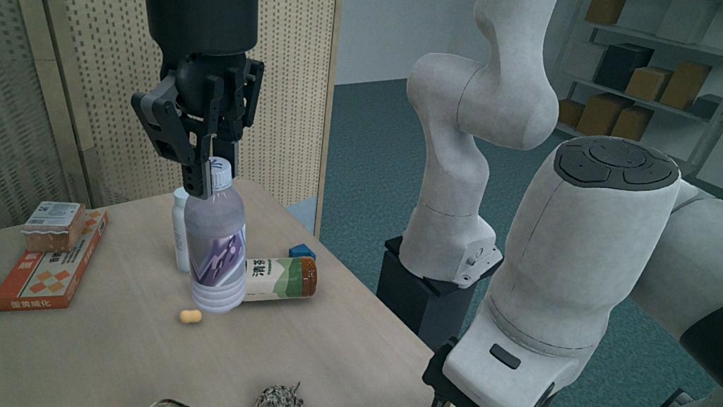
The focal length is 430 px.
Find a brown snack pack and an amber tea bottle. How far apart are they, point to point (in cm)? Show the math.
Brown snack pack: pixel (51, 219), depth ≈ 70.5 cm
Amber tea bottle: pixel (267, 283), depth ≈ 68.5 cm
Gap across the image ≈ 37.1 cm
Depth gap = 70.5 - 68.5 = 2.0 cm
Straight-line distance = √(gap across the image² + depth gap²) = √(37.1² + 2.0²) = 37.2 cm
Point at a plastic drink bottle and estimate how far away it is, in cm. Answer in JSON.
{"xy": [214, 220], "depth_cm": 38.0}
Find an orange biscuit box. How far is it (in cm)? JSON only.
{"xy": [42, 270], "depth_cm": 67.8}
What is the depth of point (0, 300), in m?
0.625
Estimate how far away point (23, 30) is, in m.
0.714
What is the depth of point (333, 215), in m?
2.311
